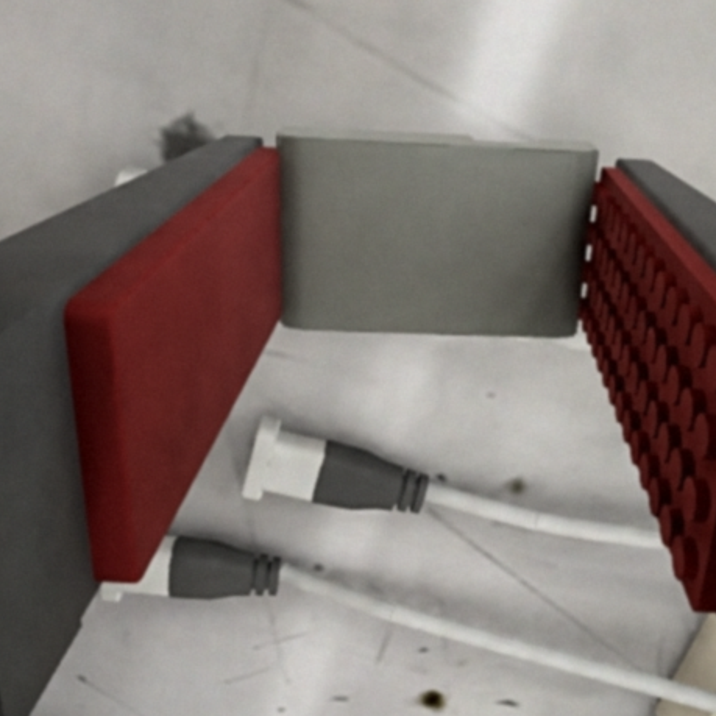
### Given the gray clip-on cover located at x=382, y=208 and the surface at x=518, y=125, return the one closer to the camera. Answer in JSON.
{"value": "gray clip-on cover located at x=382, y=208"}

### From where this photo was taken, how far away is the white cable located at x=315, y=474? (in millimetres) Answer in JSON.
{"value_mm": 180}

### hey which is further back, the surface at x=278, y=646 or the surface at x=588, y=189
Answer in JSON.
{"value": "surface at x=278, y=646"}

